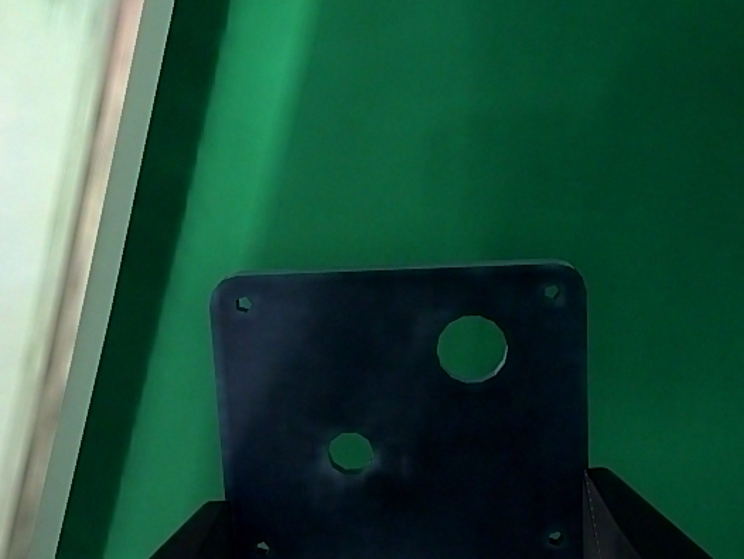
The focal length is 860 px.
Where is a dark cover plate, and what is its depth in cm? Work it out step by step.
Pixel: (344, 370)
Edge pixels: (218, 413), (588, 408)
Apparent size = √((588 − 218)² + (413 − 408)²) = 370 px
Real size ≈ 4.5 cm
Depth = focal length × real size ÷ apparent size = 860 × 4.5 ÷ 370 = 10.5 cm
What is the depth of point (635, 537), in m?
0.085
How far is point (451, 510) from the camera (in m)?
0.108
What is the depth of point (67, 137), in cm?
12.4
